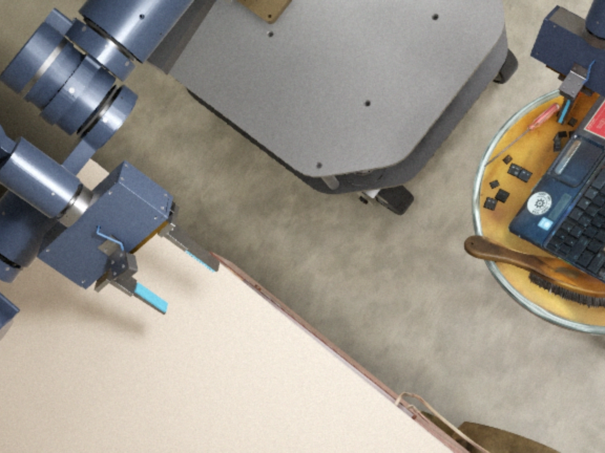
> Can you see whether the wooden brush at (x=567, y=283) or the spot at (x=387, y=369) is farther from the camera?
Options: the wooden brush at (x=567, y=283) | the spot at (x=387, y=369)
the spot at (x=387, y=369)
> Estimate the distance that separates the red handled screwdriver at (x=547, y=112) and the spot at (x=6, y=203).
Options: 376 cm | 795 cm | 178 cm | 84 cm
84 cm
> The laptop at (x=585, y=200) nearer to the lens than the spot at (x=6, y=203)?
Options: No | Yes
No
